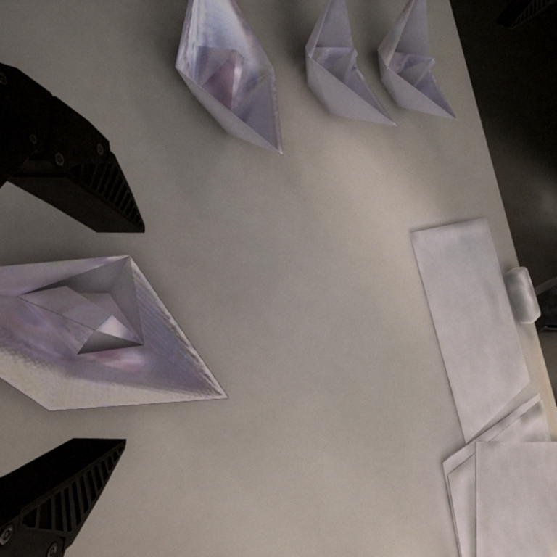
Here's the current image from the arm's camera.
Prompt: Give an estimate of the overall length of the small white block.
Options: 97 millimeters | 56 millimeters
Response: 97 millimeters

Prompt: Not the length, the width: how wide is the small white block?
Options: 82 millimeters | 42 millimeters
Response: 42 millimeters

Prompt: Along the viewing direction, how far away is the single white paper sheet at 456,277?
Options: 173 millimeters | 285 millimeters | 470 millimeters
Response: 470 millimeters

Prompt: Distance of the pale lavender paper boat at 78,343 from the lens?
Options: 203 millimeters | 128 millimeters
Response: 203 millimeters

